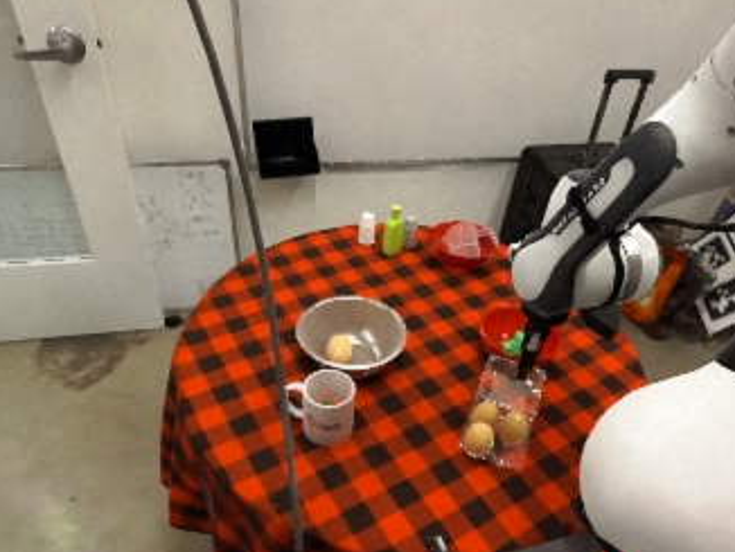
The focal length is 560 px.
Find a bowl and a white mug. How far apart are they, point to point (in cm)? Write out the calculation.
Bowl: at (334, 316), depth ≈ 108.0 cm
White mug: at (328, 384), depth ≈ 91.7 cm
Gap across the image ≈ 11.9 cm
Depth gap = 108.0 - 91.7 = 16.3 cm
Distance = sqrt(gap across the image^2 + depth gap^2) = sqrt(11.9^2 + 16.3^2) = 20.2 cm
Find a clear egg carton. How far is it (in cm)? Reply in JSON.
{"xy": [501, 393], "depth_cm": 100.8}
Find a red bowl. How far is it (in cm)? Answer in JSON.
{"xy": [443, 255], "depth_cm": 127.6}
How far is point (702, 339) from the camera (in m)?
2.386
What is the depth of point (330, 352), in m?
1.016
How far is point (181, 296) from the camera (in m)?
2.176
